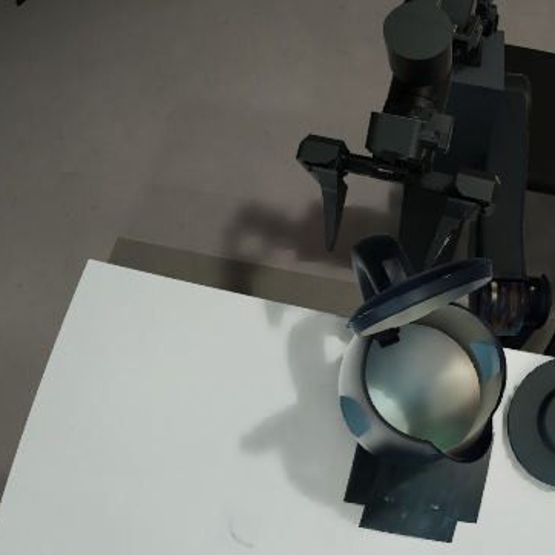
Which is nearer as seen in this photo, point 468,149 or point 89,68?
point 468,149

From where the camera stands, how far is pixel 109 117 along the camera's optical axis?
1.846 meters

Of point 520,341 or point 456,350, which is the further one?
point 520,341

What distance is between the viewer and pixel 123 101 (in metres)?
1.866

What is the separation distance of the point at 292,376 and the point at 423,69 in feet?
1.214

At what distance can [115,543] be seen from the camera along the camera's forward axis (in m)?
0.580

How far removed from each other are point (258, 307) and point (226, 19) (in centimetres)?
166.5

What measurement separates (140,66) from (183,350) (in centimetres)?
159.0

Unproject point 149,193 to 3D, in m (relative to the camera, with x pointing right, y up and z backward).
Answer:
(-0.402, 0.259, -1.685)

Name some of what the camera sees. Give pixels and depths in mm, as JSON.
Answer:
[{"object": "black kettle", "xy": [396, 379], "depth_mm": 580}]

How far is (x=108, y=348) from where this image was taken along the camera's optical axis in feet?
2.225

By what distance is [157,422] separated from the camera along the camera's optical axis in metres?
0.632

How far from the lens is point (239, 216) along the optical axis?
63.18 inches

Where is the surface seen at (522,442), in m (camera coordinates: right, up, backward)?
(0.266, -0.183, -0.547)

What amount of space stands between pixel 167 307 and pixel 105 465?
21.3 centimetres

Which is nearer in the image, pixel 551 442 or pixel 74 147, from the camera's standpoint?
pixel 551 442

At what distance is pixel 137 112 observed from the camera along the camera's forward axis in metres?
1.833

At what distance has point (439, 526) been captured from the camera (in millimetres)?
541
